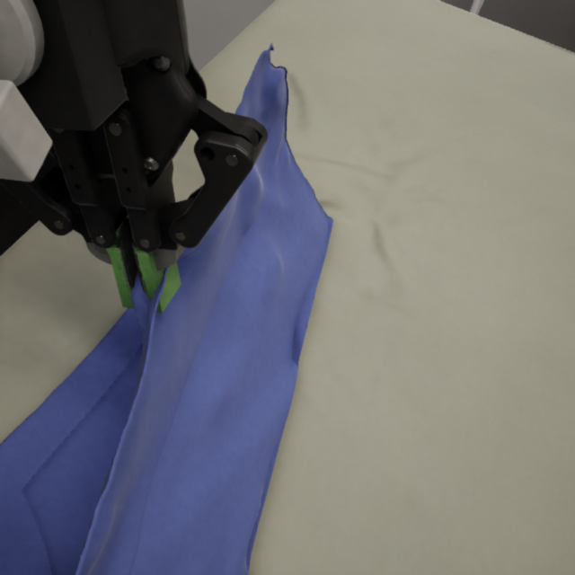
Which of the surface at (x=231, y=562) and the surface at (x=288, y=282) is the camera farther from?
the surface at (x=288, y=282)
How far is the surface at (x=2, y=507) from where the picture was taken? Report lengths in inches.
17.0 inches
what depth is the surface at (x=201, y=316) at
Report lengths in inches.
16.0 inches
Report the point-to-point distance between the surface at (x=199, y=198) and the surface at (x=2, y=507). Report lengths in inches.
12.4 inches
